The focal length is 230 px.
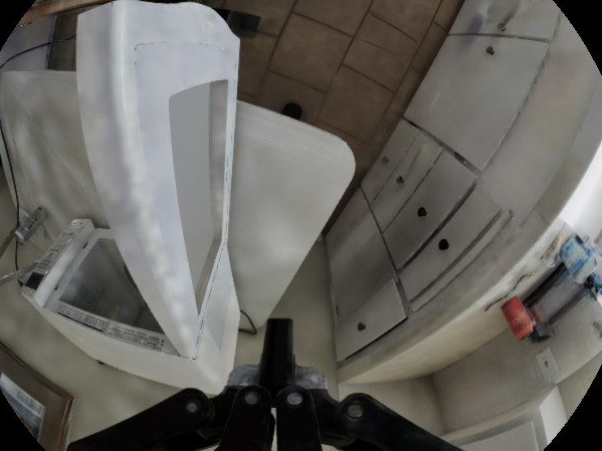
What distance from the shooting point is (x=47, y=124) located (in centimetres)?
29.9

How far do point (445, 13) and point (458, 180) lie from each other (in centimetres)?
96.8

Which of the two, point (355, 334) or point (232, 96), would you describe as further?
point (355, 334)

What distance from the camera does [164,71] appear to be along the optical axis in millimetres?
114

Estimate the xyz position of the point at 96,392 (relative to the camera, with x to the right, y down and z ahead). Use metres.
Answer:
(-0.664, 0.559, 0.413)

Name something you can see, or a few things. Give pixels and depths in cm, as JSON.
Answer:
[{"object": "white microwave", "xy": [178, 186], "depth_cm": 18.1}, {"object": "red soda can", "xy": [522, 319], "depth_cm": 39.7}]

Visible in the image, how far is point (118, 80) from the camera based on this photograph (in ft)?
0.251

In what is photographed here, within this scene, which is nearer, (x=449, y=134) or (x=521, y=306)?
(x=521, y=306)

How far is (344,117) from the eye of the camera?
1.067m

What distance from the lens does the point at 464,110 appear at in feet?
1.956

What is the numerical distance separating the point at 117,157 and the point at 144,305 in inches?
31.89

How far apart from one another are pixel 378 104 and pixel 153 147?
1.161m

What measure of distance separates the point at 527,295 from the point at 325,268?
101.2 centimetres

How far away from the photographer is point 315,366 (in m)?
0.834

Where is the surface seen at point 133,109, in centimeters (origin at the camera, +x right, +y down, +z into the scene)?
(-9.2, -6.3, 9.4)

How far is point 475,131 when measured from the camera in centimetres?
54.5

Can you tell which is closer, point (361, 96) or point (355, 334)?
point (355, 334)

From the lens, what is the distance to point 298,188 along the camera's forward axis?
1.540 feet
